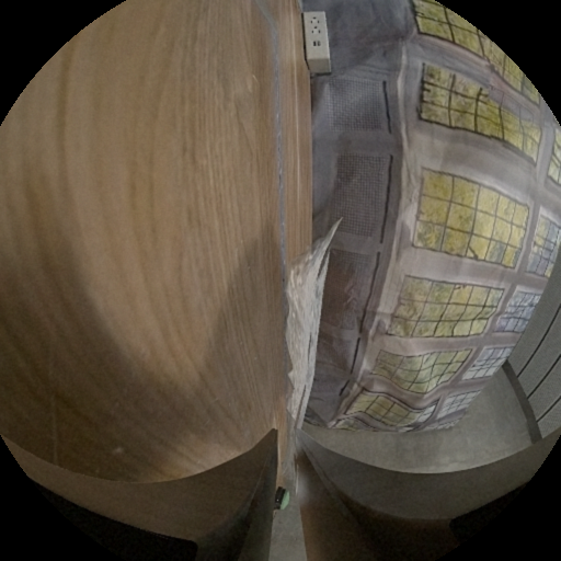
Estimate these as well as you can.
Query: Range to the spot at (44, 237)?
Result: 28mm
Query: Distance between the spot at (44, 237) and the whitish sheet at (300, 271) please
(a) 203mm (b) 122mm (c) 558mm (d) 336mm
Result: b
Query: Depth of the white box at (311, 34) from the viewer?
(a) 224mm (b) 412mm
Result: a
